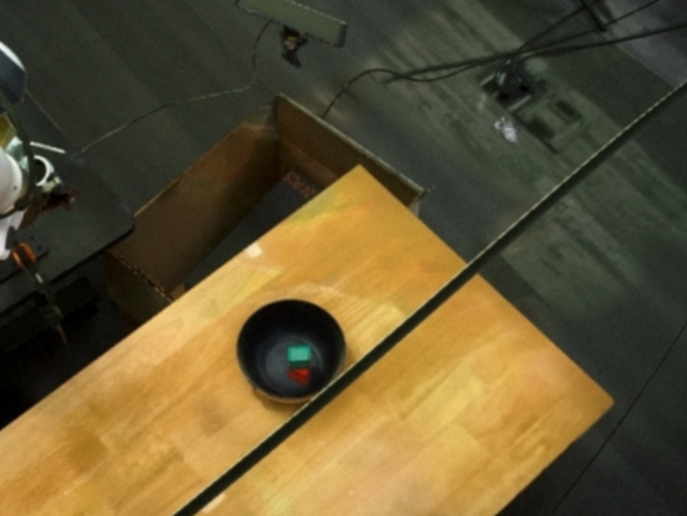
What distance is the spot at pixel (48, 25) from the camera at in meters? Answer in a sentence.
It's roughly 3.12 m from the lens.
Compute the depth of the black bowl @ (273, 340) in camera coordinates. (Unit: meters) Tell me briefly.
1.89 m or so.
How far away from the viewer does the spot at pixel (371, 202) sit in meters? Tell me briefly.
Somewhere near 2.03 m.
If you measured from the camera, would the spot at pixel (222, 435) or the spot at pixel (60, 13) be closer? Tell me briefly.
Should be the spot at pixel (222, 435).
